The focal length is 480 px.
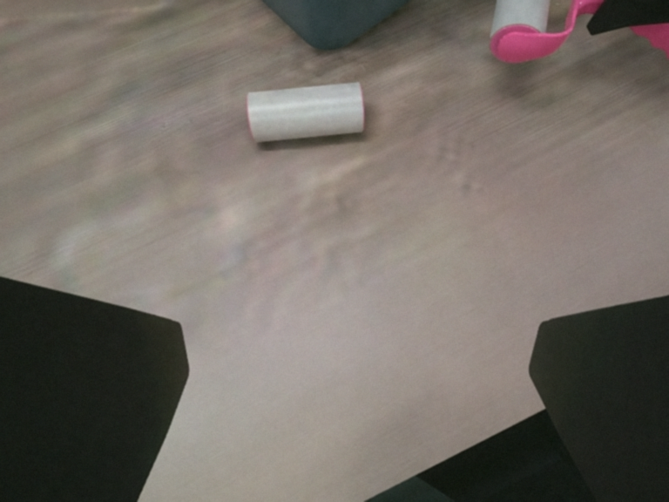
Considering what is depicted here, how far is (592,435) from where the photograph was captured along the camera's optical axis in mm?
67

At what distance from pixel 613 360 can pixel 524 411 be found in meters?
0.339

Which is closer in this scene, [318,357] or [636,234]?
[318,357]

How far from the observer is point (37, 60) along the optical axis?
1.594ft

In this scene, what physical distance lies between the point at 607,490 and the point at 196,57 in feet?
1.665

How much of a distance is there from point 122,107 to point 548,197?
1.327ft

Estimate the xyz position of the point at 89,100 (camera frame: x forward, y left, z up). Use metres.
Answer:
(0.468, 0.237, 0.146)

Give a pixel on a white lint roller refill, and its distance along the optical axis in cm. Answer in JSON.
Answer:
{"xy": [270, 116], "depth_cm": 41.3}

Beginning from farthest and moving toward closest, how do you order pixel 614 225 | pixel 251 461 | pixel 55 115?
pixel 55 115
pixel 614 225
pixel 251 461

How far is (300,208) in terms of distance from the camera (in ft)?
1.396

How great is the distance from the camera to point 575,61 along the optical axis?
18.74 inches

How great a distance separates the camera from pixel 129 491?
64 mm

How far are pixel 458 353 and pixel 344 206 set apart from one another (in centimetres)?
15.5

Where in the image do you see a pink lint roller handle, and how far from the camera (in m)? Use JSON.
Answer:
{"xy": [532, 44], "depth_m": 0.387}

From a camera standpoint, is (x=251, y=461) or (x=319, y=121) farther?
(x=319, y=121)

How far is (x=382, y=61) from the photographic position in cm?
47.9

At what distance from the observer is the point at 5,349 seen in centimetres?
4.1

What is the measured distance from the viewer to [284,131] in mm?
422

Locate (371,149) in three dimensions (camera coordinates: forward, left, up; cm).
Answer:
(44.5, -3.4, 9.3)
